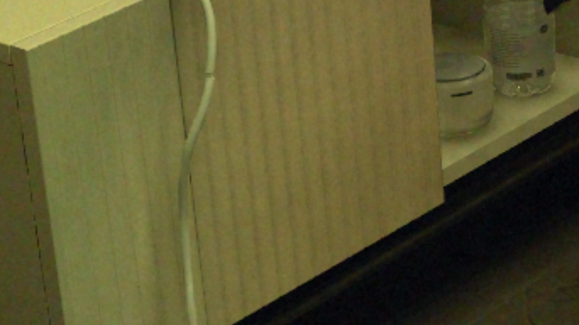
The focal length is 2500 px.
1. So how far away from us is the cabinet door at (346,100) in this picture?
(A) 4.7 ft
(B) 3.3 ft
(C) 6.8 ft
(D) 2.3 ft
(C) 6.8 ft
2. Could you estimate how much farther point (542,193) is from the camera than point (407,215)?
(A) 2.2 ft
(B) 0.3 ft
(C) 1.1 ft
(D) 0.6 ft
(C) 1.1 ft
3. Depth to point (569,185), please.
(A) 17.6 ft
(B) 8.2 ft
(C) 1.8 ft
(D) 3.9 ft
(B) 8.2 ft
4. Depth reading at the clear plastic bottle at (530,43)?
(A) 5.1 ft
(B) 7.6 ft
(B) 7.6 ft
5. Estimate the camera's range to point (92,249).
(A) 6.2 ft
(B) 8.7 ft
(A) 6.2 ft
6. Order point (419,295) and point (70,178) by distance to the camera: which is closest?
(A) point (419,295)
(B) point (70,178)
(B) point (70,178)
